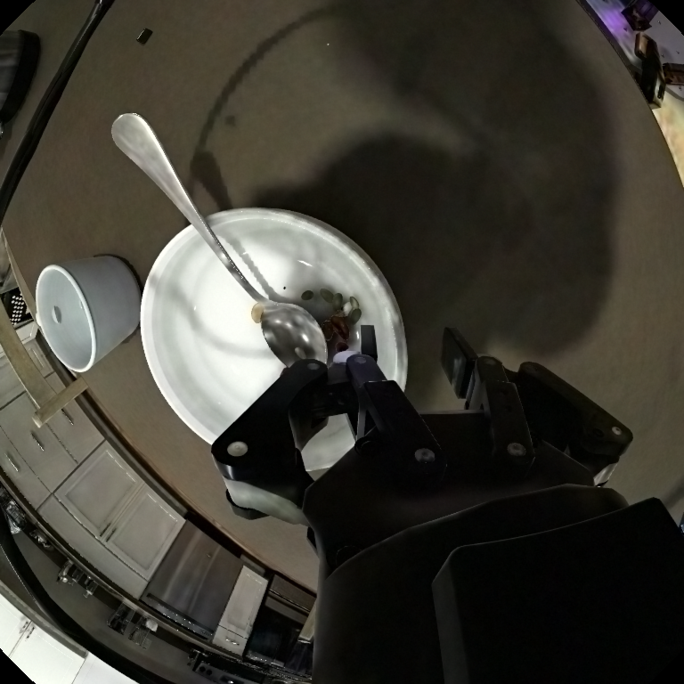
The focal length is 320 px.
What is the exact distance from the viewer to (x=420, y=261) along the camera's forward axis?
0.198m

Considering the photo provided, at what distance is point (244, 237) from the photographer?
0.181m

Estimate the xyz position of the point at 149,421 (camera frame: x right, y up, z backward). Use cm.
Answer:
(-22.1, -9.1, -30.9)

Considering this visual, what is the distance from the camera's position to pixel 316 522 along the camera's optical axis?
6.3 cm

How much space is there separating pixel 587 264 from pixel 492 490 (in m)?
0.198

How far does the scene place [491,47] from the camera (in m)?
0.127

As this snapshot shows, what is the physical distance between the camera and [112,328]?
20.1 cm

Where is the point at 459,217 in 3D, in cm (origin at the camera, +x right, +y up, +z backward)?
(7.5, 7.9, -18.2)

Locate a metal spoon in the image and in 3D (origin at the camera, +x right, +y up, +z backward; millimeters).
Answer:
(283, 330), at (-40, 8, -214)

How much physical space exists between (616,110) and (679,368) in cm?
24.4

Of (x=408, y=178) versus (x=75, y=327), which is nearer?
(x=408, y=178)

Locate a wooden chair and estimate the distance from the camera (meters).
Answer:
(13, 345), 0.370 meters

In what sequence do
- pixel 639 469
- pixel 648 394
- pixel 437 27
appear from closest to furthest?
1. pixel 437 27
2. pixel 648 394
3. pixel 639 469

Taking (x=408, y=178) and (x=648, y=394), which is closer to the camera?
(x=408, y=178)

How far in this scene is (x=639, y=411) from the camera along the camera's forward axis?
0.209 m

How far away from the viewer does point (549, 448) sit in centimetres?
7.8

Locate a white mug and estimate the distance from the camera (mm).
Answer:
(76,325), 225 mm

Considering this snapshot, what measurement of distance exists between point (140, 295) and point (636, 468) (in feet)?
1.816

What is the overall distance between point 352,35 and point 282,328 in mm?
213

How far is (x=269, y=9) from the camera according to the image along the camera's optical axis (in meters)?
0.133
